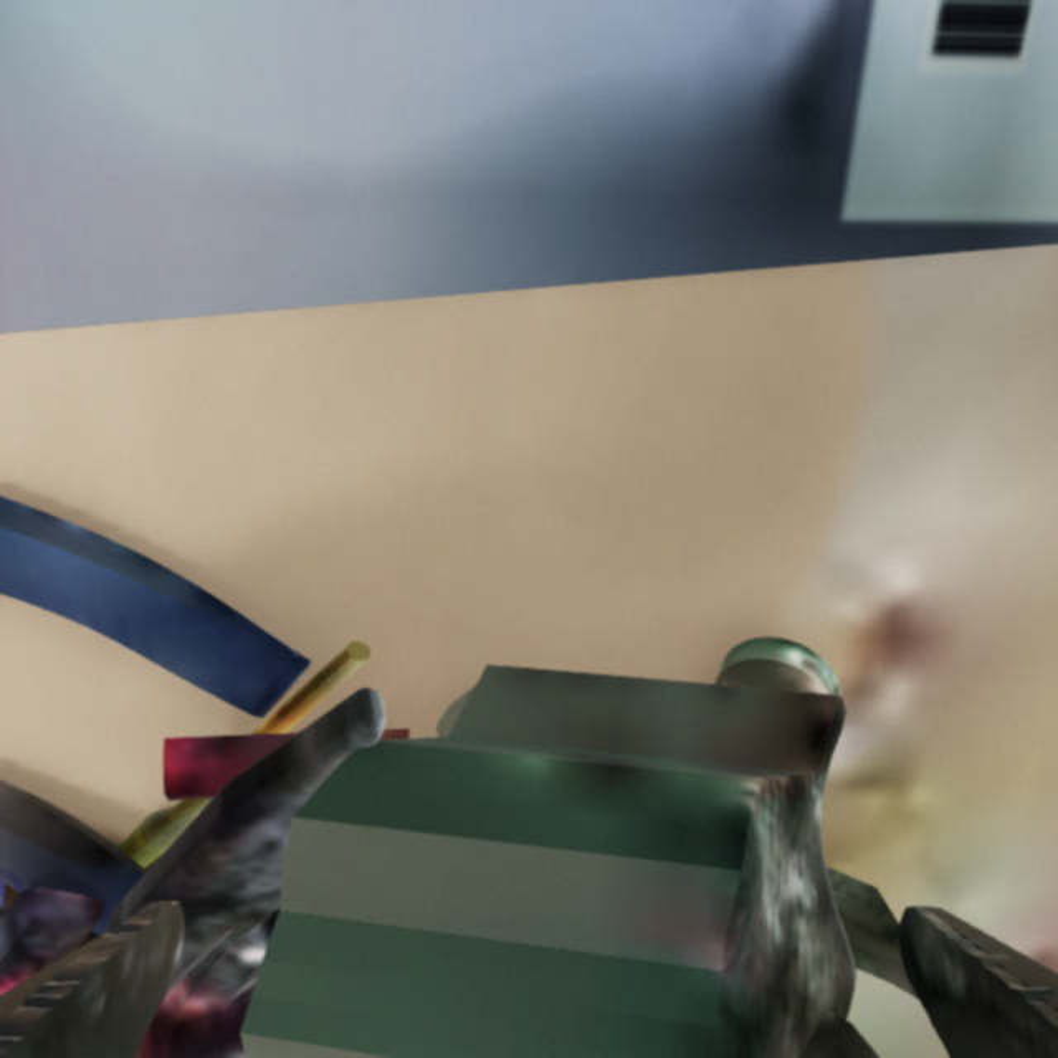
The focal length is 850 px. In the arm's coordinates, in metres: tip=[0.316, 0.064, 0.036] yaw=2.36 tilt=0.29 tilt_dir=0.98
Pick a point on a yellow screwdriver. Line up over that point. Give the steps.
Yellow screwdriver: pixel (291, 710)
Where the gripper would land: (521, 682)
Error right in the picture ≈ -0.038 m
Error up in the picture ≈ -0.008 m
Picture right, in the arm's axes = (cos(yaw), sin(yaw)) = (cos(2.36), sin(2.36)) = (-0.710, 0.704)
Picture up, in the arm's axes = (-sin(yaw), cos(yaw)) = (-0.704, -0.710)
Move = error right · picture right + error up · picture up = -0.038 · (-0.710, 0.704) + (-0.008) · (-0.704, -0.710) = (0.033, -0.021) m
New position = tip + move = (0.316, 0.064) + (0.033, -0.021) = (0.349, 0.043) m
Length of the move = √(0.033² + (-0.021)²) = 0.039 m
Lined up already (within 0.02 m)? 0.039 ≥ 0.02, so no
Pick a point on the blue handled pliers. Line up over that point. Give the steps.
Blue handled pliers: pixel (33, 559)
Where the gripper would land: (521, 682)
Error right in the picture ≈ -0.069 m
Error up in the picture ≈ 0.023 m
Picture right, in the arm's axes = (cos(yaw), sin(yaw)) = (cos(2.36), sin(2.36)) = (-0.710, 0.704)
Picture up, in the arm's axes = (-sin(yaw), cos(yaw)) = (-0.704, -0.710)
Move = error right · picture right + error up · picture up = -0.069 · (-0.710, 0.704) + 0.023 · (-0.704, -0.710) = (0.033, -0.065) m
New position = tip + move = (0.316, 0.064) + (0.033, -0.065) = (0.349, -0.001) m
Length of the move = √(0.033² + (-0.065)²) = 0.073 m
Lined up already (within 0.02 m)? 0.073 ≥ 0.02, so no
